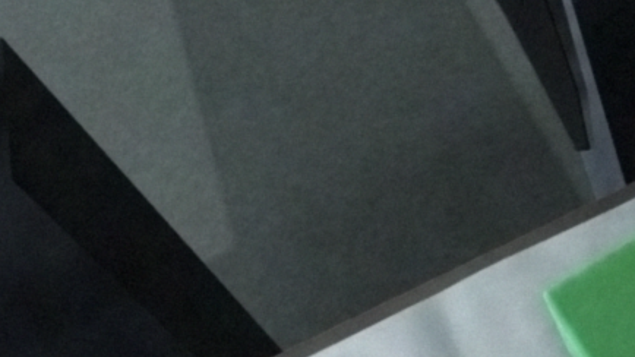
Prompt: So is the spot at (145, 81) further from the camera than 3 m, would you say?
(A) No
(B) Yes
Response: A

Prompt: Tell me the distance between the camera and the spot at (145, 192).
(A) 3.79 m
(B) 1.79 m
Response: B

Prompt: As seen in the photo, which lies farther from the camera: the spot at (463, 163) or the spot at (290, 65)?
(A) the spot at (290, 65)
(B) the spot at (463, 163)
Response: A

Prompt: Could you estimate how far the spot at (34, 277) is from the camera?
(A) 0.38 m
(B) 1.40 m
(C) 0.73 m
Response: C

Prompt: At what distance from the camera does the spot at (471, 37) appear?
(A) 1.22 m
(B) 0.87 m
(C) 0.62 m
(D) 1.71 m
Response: D

